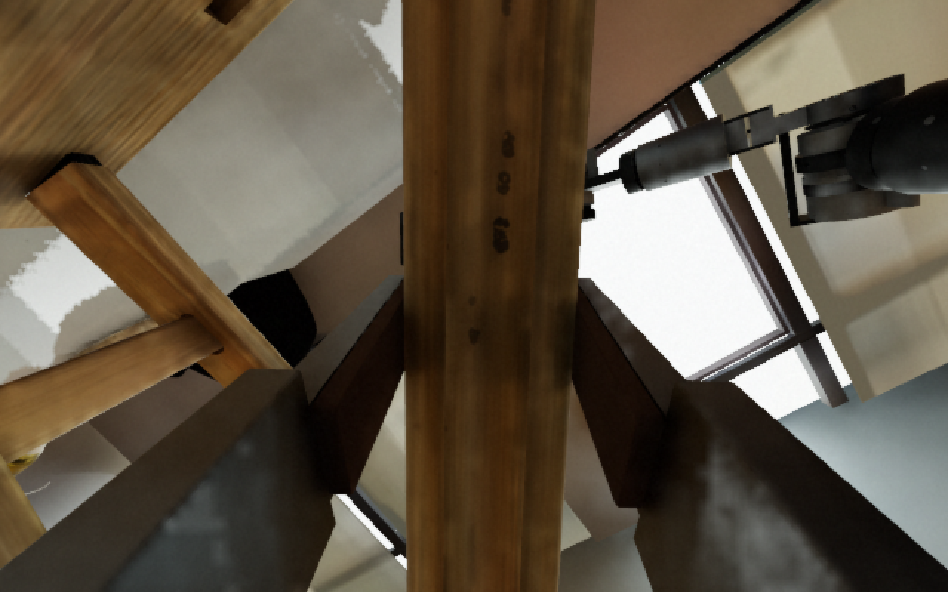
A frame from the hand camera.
**How much farther forward along the approach axis is the wooden stool leg located at (99,236) than the fingertips in cm? Leave out the unit.**
9

**How far must the fingertips go to be at the wooden bar located at (108,378) in cm? Leave out the unit.**
18

**Which side would I find the wooden stool leg located at (99,236) on relative to my fingers, left or right?**
left

